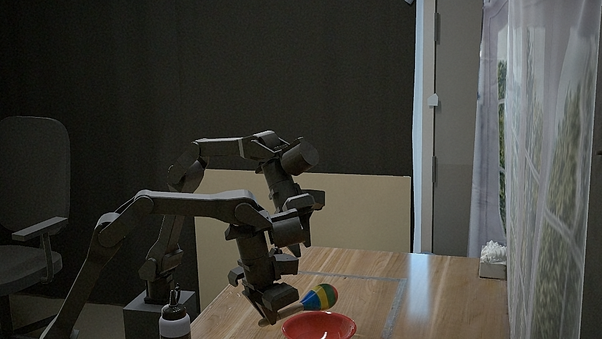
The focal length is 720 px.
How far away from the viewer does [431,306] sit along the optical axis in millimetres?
1786

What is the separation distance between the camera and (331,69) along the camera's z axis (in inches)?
128.79

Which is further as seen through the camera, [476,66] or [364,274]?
[476,66]

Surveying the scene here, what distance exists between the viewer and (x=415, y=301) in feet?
5.969

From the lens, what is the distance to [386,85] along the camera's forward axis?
3.221 metres

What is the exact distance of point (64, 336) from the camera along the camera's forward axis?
1.357m

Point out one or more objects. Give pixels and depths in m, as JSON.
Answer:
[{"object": "tissue box", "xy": [488, 271], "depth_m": 1.944}, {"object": "multicoloured maraca", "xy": [317, 294], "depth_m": 1.484}, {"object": "crumpled tissue", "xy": [498, 253], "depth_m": 1.948}]

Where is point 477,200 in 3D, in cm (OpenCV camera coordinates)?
(52.4, 9.2, 212.6)

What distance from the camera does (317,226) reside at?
11.301 ft

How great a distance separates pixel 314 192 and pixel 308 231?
10.5 cm

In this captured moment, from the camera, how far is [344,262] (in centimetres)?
210.3

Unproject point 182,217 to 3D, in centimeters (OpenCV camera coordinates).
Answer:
(-29.4, 11.9, 178.0)

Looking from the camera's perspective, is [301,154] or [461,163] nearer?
[301,154]

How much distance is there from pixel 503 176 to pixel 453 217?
52.18 inches

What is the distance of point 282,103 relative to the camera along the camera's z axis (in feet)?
11.132

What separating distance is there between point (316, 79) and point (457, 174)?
0.775 m

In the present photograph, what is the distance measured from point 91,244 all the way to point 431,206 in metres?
2.241
